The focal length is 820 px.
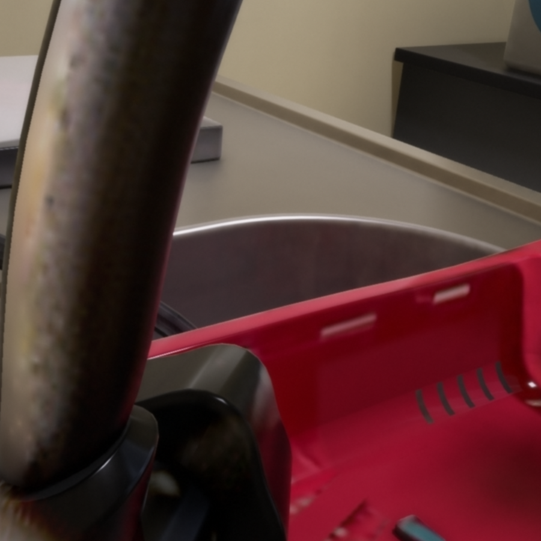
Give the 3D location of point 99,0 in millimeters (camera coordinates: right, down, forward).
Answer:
(-16, -25, 76)

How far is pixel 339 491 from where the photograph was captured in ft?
1.29

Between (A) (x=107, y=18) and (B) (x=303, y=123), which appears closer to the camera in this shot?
(A) (x=107, y=18)

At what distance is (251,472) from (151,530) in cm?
2.3

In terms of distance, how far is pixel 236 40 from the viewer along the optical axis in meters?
1.66

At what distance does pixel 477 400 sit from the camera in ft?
1.55

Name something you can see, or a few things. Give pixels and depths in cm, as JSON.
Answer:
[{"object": "metallic tap spout", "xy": [170, 15], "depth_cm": 7.8}]

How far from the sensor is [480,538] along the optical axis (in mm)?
368

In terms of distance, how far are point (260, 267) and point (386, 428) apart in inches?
6.93

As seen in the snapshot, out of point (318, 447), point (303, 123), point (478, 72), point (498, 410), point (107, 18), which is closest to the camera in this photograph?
point (107, 18)

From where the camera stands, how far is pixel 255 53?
1697 mm

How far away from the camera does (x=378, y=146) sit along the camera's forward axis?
0.72 meters

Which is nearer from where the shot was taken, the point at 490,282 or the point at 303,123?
the point at 490,282

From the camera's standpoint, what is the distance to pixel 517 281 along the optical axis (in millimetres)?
487

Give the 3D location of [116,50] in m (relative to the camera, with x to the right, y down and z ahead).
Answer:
(-0.014, -0.021, 0.077)

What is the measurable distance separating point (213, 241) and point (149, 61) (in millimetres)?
470

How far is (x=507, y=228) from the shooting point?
58.1 centimetres

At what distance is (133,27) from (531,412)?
17.22 inches
